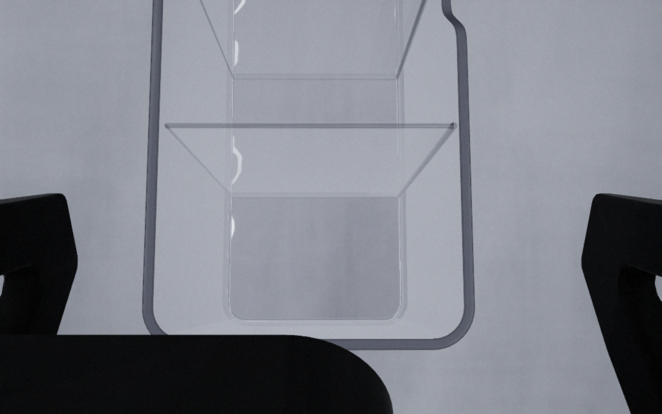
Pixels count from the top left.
From where the picture was taken, the point at [546, 53] is about 237 mm away.
Of the point at [447, 349] and the point at [622, 326], the camera is closer to the point at [622, 326].
The point at [586, 57] lies at roughly 237 mm from the camera.
The camera is separated from the point at [256, 376] by 33 mm.
Between the point at [52, 204] and the point at [15, 30], the object deeper in the scene is the point at [15, 30].
Measured in 3D, the distance from the point at [586, 57] to the point at [546, 53] is 14 mm.
The straight-line distance between the point at [52, 204] and the point at [447, 349] is 149 mm.
